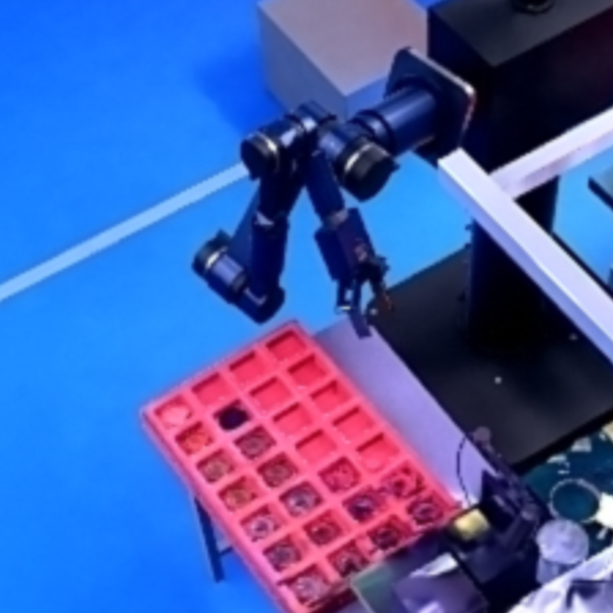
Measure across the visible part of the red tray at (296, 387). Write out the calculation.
Real span ≈ 35.9 cm
Opposite edges: (219, 522), (371, 406)
Span in the image = √((371 − 219)² + (522 − 406)²) = 191 px
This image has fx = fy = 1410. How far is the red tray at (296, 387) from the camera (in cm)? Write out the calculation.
Depth = focal length × real span / span in the image = 1410 × 35.9 / 191 = 265.0 cm
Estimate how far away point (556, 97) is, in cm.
237.8
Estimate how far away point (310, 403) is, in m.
2.602
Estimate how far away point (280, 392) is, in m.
2.647
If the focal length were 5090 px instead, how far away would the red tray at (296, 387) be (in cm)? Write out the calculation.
Depth = focal length × real span / span in the image = 5090 × 35.9 / 191 = 956.7 cm
